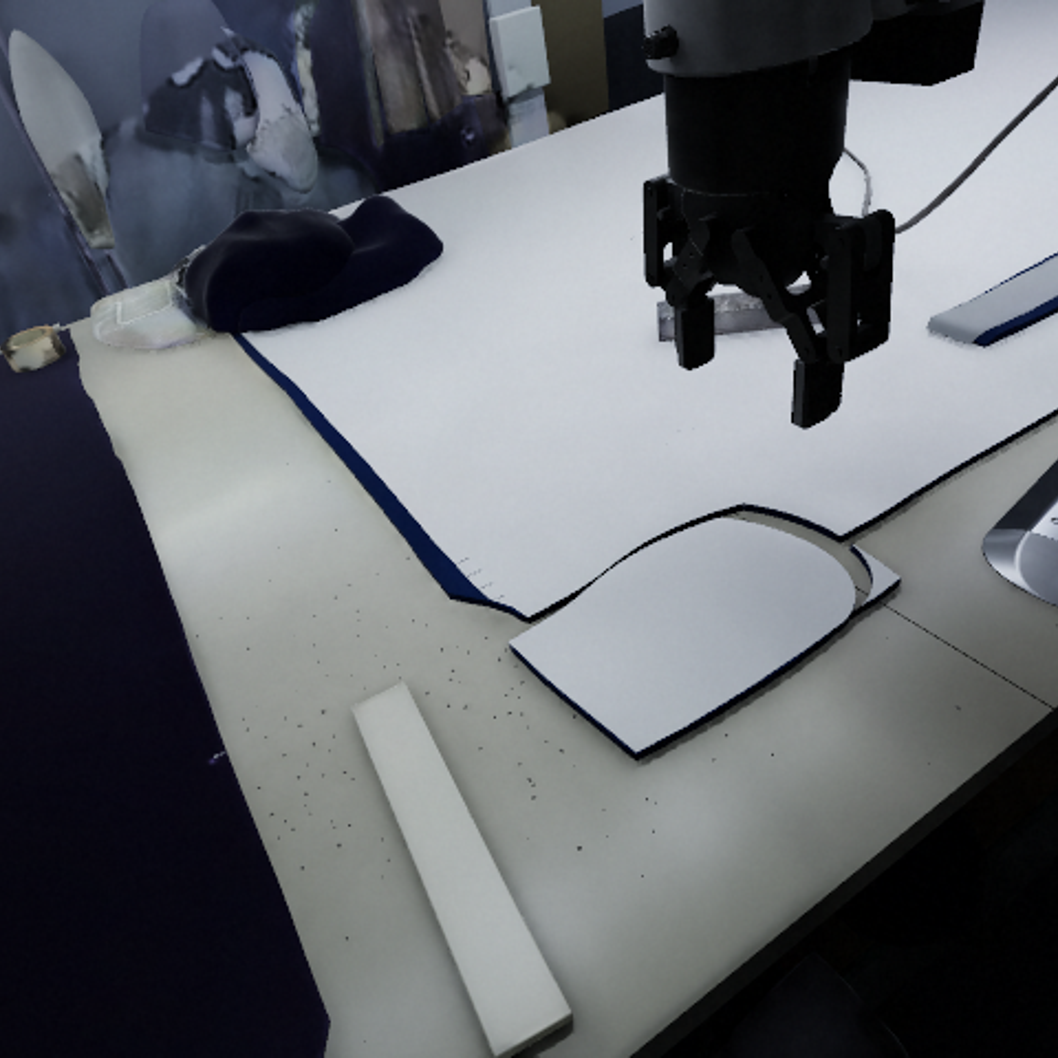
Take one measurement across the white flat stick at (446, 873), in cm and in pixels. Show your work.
Real size: about 5.0 cm
Edges: (423, 885), (489, 853)
Apparent size = sqrt((489 - 423)^2 + (885 - 853)^2) = 73 px
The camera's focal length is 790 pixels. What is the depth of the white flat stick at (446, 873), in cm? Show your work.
Depth = focal length * real size / apparent size = 790 * 5.0 / 73 = 54.1 cm
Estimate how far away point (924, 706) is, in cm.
59.3
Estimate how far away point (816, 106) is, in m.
0.31
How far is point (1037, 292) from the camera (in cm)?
98.5
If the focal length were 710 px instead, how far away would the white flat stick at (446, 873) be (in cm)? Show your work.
Depth = focal length * real size / apparent size = 710 * 5.0 / 73 = 48.6 cm
